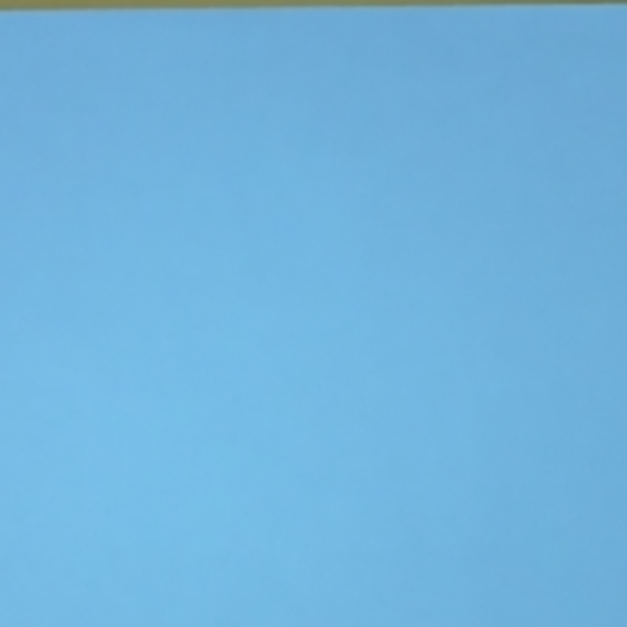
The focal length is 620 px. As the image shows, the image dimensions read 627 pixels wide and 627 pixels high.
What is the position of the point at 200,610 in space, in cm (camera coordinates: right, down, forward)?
(-1.6, 4.3, 8.0)

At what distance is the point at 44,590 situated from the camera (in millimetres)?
77

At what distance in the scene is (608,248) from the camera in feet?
0.437

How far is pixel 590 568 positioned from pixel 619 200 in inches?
2.96

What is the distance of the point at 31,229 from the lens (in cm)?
11.4

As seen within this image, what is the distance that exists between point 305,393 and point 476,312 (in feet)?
0.116

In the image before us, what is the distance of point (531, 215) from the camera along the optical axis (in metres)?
0.135

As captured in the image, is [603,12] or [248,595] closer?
[248,595]

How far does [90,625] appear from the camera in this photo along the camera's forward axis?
76mm

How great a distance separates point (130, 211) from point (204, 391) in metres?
0.042

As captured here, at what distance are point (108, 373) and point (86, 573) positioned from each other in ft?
0.111

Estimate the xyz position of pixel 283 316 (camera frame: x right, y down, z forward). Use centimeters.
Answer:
(-0.7, 0.2, 11.2)

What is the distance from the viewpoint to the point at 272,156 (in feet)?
0.441

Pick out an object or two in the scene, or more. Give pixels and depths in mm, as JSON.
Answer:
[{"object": "light blue mailer box", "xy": [437, 386], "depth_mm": 109}]

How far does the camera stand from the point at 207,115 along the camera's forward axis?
13.9 centimetres

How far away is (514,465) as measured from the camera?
0.338 ft
